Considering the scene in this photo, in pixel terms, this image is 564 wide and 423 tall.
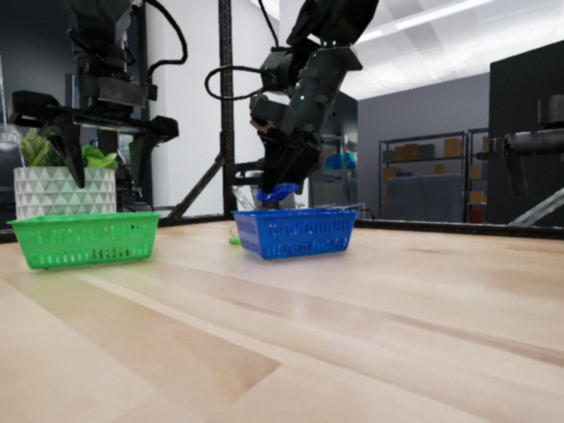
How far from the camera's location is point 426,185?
1.562 metres

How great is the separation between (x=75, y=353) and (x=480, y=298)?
27.9cm

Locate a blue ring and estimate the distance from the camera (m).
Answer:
(285, 189), 0.405 m

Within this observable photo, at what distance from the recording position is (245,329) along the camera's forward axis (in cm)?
19.0

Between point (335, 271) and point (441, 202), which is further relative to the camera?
point (441, 202)

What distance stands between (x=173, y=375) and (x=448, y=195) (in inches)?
62.42

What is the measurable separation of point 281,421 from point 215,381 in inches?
1.54

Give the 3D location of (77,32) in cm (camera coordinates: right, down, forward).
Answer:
(-21.7, -19.1, 32.2)

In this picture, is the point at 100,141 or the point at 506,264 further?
the point at 100,141

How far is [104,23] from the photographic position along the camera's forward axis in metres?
0.306

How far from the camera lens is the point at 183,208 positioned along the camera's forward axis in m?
0.869

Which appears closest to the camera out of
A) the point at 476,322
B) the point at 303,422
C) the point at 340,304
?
the point at 303,422

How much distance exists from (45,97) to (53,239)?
0.511 feet

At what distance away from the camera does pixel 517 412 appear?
0.378 feet

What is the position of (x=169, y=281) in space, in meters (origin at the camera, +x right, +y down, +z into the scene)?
(-0.111, 0.069, 0.298)

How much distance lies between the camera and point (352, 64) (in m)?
0.400

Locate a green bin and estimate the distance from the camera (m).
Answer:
(47, 250), 0.340 m

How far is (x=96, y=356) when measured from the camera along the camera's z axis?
0.160m

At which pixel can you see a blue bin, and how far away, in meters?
(258,237), 0.364 meters

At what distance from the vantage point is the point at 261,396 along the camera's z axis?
0.416 feet
